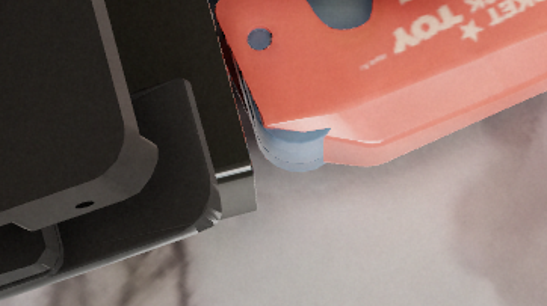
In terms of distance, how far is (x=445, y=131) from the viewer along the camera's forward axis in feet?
1.560

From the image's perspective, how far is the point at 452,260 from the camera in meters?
0.480

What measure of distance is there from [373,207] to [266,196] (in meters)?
0.018

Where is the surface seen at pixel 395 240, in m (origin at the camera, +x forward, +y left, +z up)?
(0.482, -0.021, -0.015)

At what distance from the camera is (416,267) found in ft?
1.576

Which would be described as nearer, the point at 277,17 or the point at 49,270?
the point at 49,270

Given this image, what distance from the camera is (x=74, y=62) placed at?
34.6 cm

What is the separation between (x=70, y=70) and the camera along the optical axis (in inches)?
13.63

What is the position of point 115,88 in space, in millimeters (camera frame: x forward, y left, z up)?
(345, 19, 8)

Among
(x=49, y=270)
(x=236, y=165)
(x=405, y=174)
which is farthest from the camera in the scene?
(x=405, y=174)

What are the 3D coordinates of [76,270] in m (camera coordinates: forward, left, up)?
(0.373, 0.026, -0.015)

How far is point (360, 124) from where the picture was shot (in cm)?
46.5

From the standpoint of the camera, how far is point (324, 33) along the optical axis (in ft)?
1.532

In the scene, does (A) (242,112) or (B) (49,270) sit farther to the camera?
(A) (242,112)

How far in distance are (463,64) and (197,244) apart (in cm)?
5.6

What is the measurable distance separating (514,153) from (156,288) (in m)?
0.065

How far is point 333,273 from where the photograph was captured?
480mm

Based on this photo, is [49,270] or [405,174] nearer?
[49,270]

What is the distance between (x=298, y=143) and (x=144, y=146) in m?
0.116

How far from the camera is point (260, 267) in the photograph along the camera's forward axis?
1.576ft

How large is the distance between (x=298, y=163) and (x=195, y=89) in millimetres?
27

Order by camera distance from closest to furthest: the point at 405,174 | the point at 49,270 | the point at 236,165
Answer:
the point at 49,270
the point at 236,165
the point at 405,174
